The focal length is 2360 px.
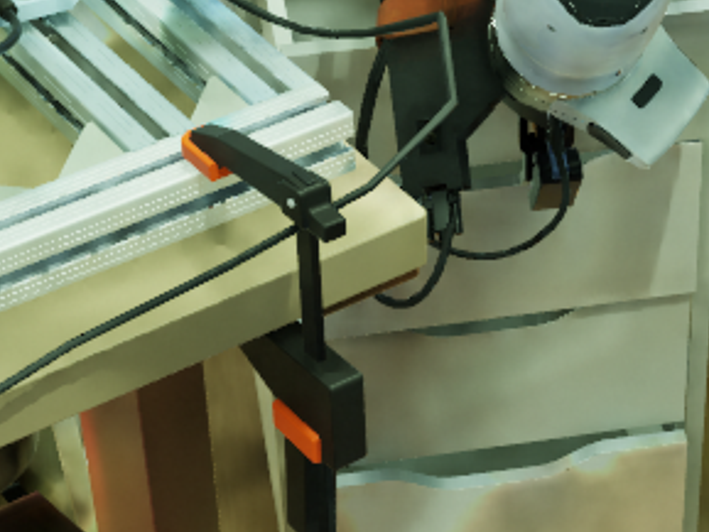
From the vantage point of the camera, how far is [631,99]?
1336 mm

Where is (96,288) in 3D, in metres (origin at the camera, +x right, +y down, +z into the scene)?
(-0.126, 0.011, 1.167)

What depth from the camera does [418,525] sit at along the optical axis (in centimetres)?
195.7

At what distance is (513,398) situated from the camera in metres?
1.91

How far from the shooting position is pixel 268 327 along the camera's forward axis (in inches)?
46.59

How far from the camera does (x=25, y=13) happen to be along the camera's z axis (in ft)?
4.21

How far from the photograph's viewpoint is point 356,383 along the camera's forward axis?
1161mm

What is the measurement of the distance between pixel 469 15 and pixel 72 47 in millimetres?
236

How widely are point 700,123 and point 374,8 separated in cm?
27.4

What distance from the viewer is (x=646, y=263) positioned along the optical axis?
183.3cm

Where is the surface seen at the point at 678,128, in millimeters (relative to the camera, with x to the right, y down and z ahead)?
(185, -79, 1345)

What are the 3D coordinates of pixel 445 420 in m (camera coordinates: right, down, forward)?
(0.074, 0.126, 1.916)

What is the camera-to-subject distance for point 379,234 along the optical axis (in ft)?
3.92

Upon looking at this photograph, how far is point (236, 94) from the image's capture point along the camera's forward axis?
124.4 cm
